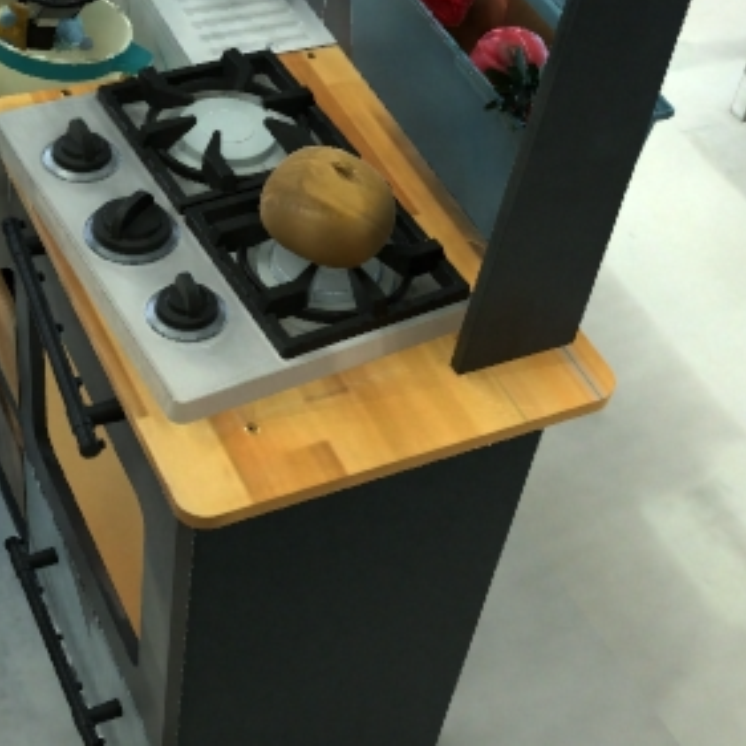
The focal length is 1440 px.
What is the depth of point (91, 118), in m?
1.00
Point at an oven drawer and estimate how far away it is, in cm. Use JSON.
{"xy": [78, 611], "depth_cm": 124.3}
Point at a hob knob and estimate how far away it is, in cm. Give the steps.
Position in the image: (134, 234)
Edge pixels: (98, 242), (164, 209)
Size in pixels = sqrt((164 - 98)**2 + (242 - 209)**2) = 74 px
True size ~ 5.0 cm
Distance from the camera = focal length * true size / size in pixels = 1440 * 5.0 / 74 = 97.3 cm
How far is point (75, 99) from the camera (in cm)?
101.6
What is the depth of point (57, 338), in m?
0.96
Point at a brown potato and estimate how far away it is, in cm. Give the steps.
Position in the image: (306, 195)
Edge pixels: (270, 172), (385, 241)
Size in pixels = sqrt((385 - 270)**2 + (241 - 172)**2) = 134 px
True size ~ 8.3 cm
Distance from the camera = focal length * true size / size in pixels = 1440 * 8.3 / 134 = 89.2 cm
